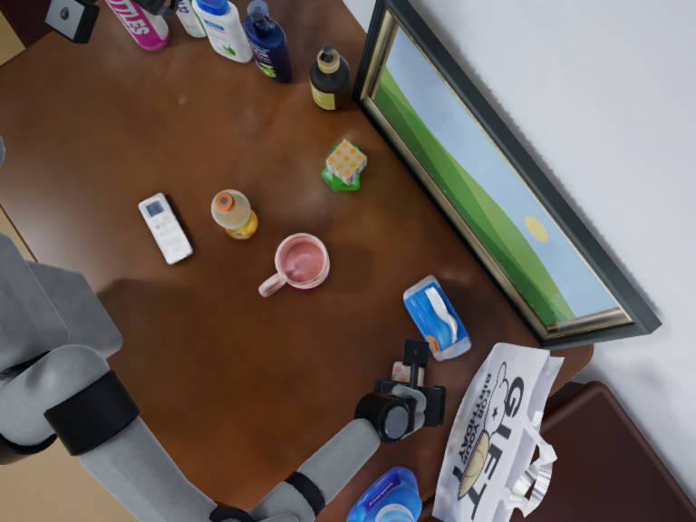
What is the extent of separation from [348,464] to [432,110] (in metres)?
0.572

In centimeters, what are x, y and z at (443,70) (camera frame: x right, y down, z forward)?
(13.7, -27.2, 92.9)

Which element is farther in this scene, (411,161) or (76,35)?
(411,161)

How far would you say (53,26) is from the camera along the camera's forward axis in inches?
25.55

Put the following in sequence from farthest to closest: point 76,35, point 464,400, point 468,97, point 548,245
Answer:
point 464,400
point 548,245
point 468,97
point 76,35

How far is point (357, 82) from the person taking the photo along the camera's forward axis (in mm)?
1211

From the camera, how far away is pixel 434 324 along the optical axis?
1.153m

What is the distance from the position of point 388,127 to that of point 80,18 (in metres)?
0.704

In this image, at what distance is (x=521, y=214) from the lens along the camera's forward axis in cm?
102.3

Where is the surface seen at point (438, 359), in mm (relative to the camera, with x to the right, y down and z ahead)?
(168, 184, 1215)

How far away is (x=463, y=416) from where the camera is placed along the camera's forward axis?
3.881ft

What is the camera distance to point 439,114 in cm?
105.7

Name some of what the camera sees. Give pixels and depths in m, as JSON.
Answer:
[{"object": "blue detergent bottle", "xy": [396, 488], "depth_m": 1.064}, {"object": "pink mug", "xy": [309, 253], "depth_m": 1.246}, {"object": "patterned cube", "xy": [350, 161], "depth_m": 1.180}, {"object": "white gift bag", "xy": [490, 438], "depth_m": 1.016}, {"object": "blue tissue pack", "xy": [446, 345], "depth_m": 1.156}]

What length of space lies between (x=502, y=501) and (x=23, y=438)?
64.0 cm

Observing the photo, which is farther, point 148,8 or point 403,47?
point 403,47

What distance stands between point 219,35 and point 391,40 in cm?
34.6

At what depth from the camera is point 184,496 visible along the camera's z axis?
757 millimetres

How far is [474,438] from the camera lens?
109.8cm
